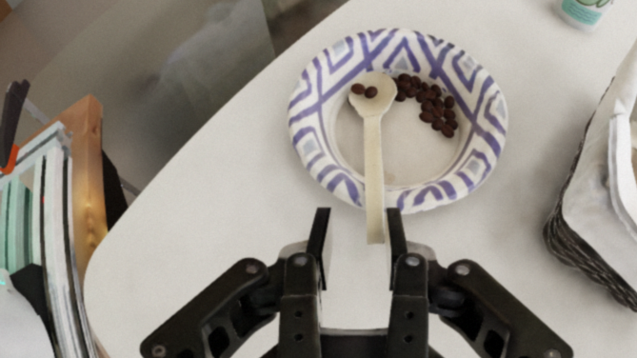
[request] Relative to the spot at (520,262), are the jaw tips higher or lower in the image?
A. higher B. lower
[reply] A
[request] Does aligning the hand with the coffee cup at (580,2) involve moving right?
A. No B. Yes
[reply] B
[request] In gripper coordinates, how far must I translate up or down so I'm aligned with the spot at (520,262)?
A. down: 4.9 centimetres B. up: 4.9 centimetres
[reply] A
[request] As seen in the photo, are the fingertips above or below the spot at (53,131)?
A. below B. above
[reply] A
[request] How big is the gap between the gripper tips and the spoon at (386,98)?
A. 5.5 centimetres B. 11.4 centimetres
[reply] B
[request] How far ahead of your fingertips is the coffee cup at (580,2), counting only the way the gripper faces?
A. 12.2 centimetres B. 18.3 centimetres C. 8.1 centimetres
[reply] B
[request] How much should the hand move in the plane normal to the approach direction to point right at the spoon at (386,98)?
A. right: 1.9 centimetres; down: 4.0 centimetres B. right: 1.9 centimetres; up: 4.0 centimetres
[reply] B
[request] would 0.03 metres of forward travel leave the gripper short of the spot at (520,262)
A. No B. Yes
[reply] A
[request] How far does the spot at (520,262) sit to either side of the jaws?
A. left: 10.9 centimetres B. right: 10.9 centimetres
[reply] B
